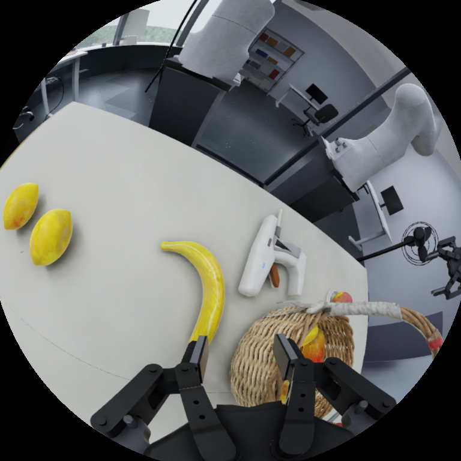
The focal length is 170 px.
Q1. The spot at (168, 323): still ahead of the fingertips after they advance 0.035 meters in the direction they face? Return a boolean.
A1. true

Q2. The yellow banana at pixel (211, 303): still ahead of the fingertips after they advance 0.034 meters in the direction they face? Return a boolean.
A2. true

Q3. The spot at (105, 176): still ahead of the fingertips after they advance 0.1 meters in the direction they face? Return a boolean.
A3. false

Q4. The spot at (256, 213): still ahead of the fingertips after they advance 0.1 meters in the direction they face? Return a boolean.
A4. true

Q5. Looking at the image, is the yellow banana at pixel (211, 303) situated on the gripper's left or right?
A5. Left, as far as I can tell.

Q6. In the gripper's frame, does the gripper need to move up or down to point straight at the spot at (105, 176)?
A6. Go up.

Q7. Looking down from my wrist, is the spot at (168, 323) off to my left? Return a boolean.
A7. true

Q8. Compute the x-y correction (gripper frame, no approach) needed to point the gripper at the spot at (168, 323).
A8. Shift 0.086 meters left and 0.021 meters down.

